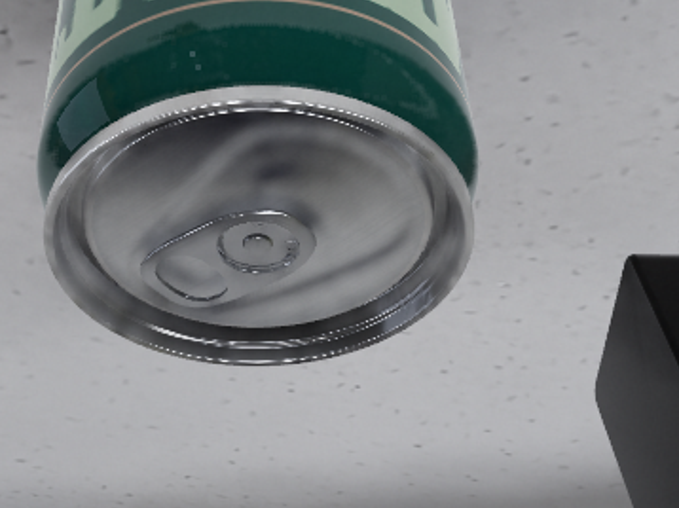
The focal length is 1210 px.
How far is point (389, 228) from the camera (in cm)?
15.3
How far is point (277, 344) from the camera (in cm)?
17.2
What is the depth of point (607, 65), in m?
0.272
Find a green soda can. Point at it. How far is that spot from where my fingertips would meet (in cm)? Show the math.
Where the fingertips would meet: at (239, 259), depth ≈ 13.8 cm
Green soda can: at (177, 171), depth ≈ 14.5 cm
Forward = object depth - fingertip depth = 14.5 - 13.8 = 0.7 cm
Right of the fingertips ≈ -0.7 cm
Down from the fingertips ≈ -1.0 cm
Total distance = √(forward² + right² + down²) = √(0.7² + (-0.7)² + (-1.0)²) = 1.4 cm
